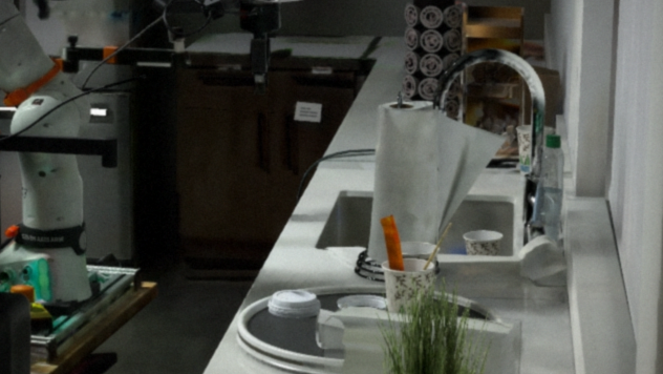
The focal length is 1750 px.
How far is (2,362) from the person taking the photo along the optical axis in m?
1.694

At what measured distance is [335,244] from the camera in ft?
13.275

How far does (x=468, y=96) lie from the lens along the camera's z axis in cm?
449.1

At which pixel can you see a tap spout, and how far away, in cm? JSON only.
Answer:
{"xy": [536, 92], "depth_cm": 369.6}

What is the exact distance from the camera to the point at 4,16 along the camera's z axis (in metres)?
3.149

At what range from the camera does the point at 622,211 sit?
308.3 centimetres

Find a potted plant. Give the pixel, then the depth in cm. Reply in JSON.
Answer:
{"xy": [423, 367], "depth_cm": 213.6}

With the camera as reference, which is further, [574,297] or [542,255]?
[542,255]

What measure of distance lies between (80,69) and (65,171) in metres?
0.548

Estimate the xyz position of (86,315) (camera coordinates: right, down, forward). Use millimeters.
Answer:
(-452, 237, 3225)

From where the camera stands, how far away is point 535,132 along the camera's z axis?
12.196 ft

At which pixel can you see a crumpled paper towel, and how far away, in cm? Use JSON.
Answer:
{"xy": [550, 256], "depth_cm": 333.4}

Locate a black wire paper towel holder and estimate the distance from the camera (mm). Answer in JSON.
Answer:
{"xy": [358, 269], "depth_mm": 3362}

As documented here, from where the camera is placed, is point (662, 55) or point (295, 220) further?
point (295, 220)

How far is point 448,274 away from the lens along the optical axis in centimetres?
335.9

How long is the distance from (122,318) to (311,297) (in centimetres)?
48.7

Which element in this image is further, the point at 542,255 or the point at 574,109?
the point at 574,109

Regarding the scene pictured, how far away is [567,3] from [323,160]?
30.95 inches

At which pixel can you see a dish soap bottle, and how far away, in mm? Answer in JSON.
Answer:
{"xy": [551, 184], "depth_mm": 3534}

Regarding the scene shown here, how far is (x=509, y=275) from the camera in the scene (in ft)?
11.010

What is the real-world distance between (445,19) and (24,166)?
5.134ft

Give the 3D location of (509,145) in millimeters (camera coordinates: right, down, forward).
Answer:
(461, -107, 4530)
